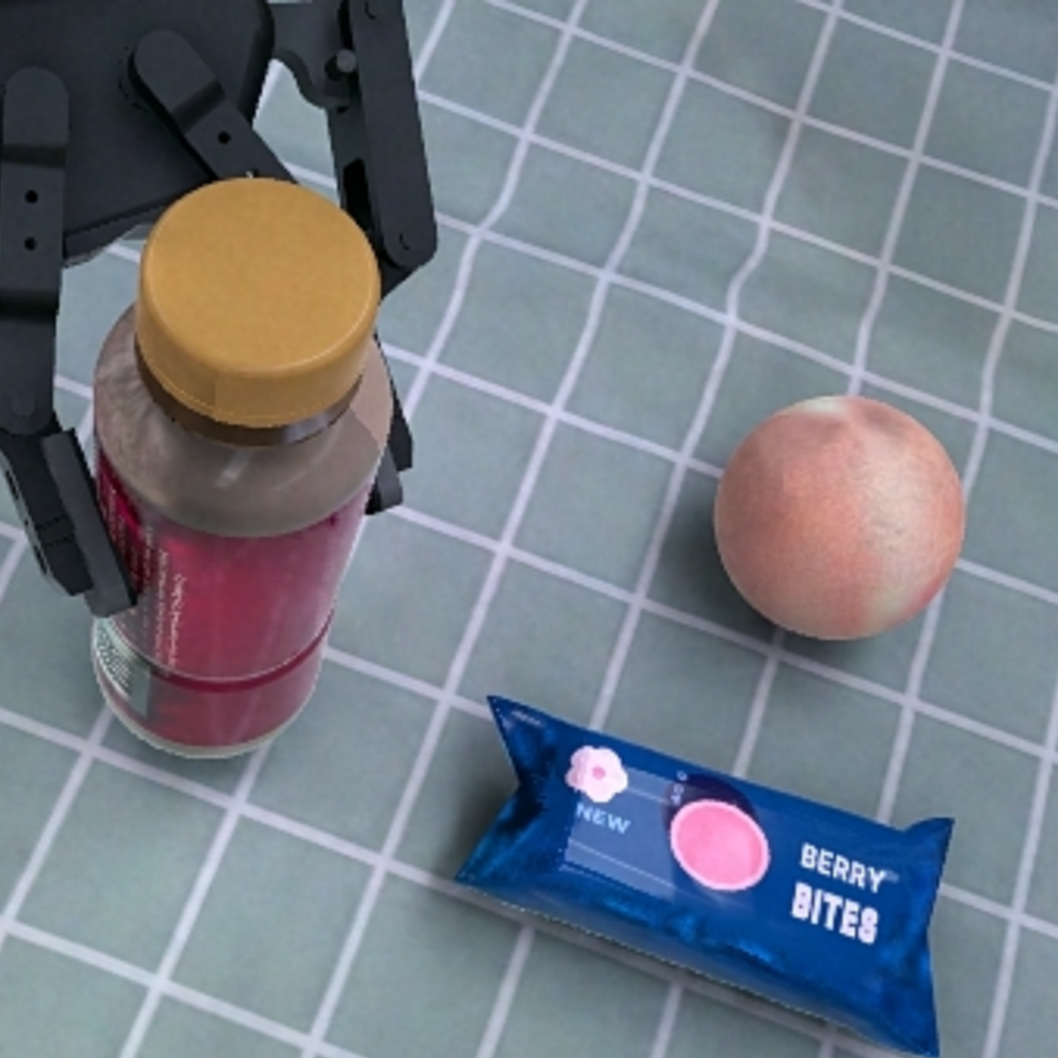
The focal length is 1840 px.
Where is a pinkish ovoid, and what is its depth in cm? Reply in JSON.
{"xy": [828, 510], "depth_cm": 44.2}
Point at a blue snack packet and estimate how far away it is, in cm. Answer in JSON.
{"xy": [791, 897], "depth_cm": 42.1}
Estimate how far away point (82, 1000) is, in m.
0.423
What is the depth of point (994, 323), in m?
0.545
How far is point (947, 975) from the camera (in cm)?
45.3
